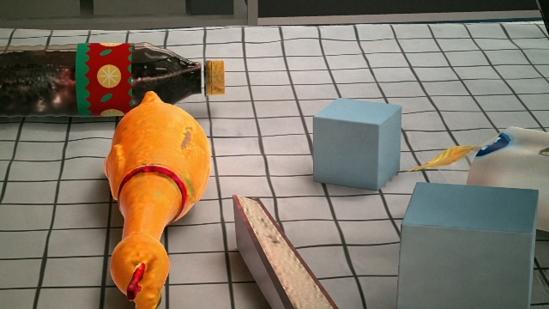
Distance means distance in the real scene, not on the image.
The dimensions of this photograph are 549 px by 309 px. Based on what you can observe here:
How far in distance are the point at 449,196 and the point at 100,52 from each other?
1.429 feet

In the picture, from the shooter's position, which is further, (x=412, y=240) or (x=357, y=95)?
(x=357, y=95)

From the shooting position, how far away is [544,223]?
91.3 centimetres

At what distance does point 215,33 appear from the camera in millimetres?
1414

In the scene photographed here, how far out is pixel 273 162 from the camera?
3.490 feet

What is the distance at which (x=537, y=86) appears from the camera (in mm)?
1252

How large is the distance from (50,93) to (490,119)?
1.173 ft

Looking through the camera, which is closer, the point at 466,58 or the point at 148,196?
the point at 148,196

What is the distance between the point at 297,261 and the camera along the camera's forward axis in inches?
32.59

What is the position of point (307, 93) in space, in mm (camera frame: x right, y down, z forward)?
(29, -52, 1232)

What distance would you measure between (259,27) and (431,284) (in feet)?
2.293

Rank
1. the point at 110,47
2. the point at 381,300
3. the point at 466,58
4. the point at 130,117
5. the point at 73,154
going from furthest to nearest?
the point at 466,58 > the point at 110,47 > the point at 73,154 > the point at 130,117 > the point at 381,300

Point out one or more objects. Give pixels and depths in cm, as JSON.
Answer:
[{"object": "orange rubber chicken", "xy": [141, 161], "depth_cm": 92.3}, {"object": "small light blue block", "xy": [356, 129], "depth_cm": 99.3}]

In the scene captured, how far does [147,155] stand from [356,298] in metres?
0.182

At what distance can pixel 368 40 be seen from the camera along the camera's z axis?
4.578ft

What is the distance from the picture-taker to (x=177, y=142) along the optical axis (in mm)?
945

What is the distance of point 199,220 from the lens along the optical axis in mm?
951

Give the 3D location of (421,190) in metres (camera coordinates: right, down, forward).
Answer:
(0.083, 0.021, 0.804)
